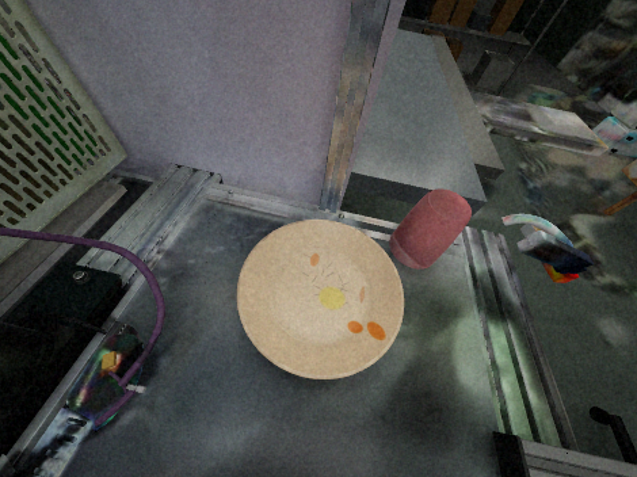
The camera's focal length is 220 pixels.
Q: Tell me the distance between the camera and the beige plate at (325, 317).
A. 13.3 centimetres
B. 6.5 centimetres
C. 26.9 centimetres
A: C
Q: How far from the dusty red cup at (411, 240) is the white file rack at (29, 30)?
A. 15.3 centimetres
B. 50.8 centimetres
C. 27.9 centimetres
A: B
Q: Not the pixel distance, the real one: how far is the beige plate at (325, 317) from the surface at (83, 195)?
A. 40.6 centimetres
B. 22.3 centimetres
C. 73.8 centimetres
A: A
Q: Please determine how far apart the surface at (218, 403) and the surface at (15, 334) are.
A. 17.7 centimetres
B. 5.6 centimetres
C. 9.9 centimetres
D. 31.4 centimetres
A: A
Q: Need depth of the surface at (15, 334) from the camera.
A. 18.7 centimetres
B. 7.1 centimetres
C. 11.5 centimetres
A: A
Q: camera to the surface at (504, 317) distance pls
A. 30.6 centimetres
B. 55.6 centimetres
A: A
Q: Quick one: depth of the white file rack at (29, 30)?
A. 42.8 centimetres
B. 15.7 centimetres
C. 25.9 centimetres
D. 70.4 centimetres
A: C
